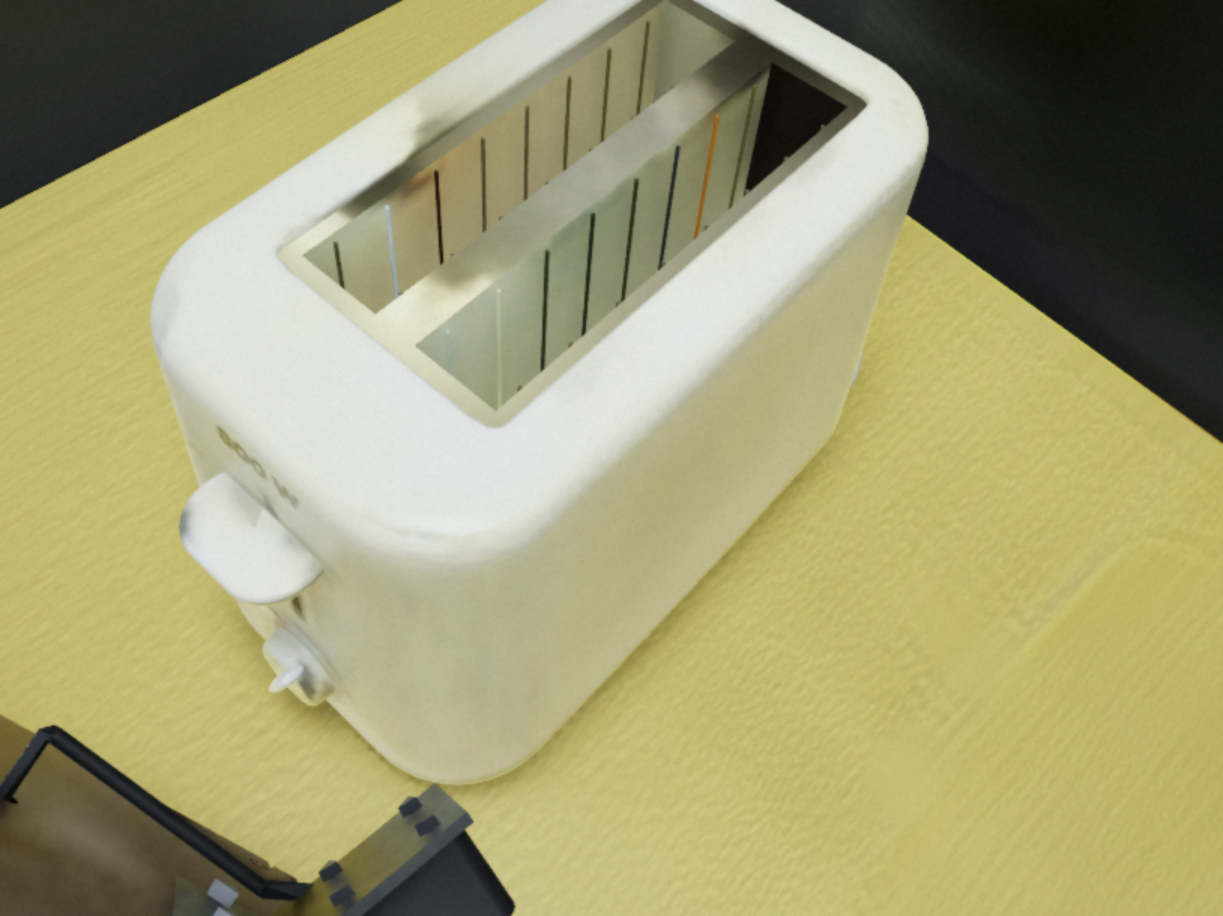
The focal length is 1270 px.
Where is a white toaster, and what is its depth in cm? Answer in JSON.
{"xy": [486, 415], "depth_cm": 30.6}
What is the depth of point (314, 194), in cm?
34.4
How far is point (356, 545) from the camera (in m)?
0.289
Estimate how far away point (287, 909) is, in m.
0.209
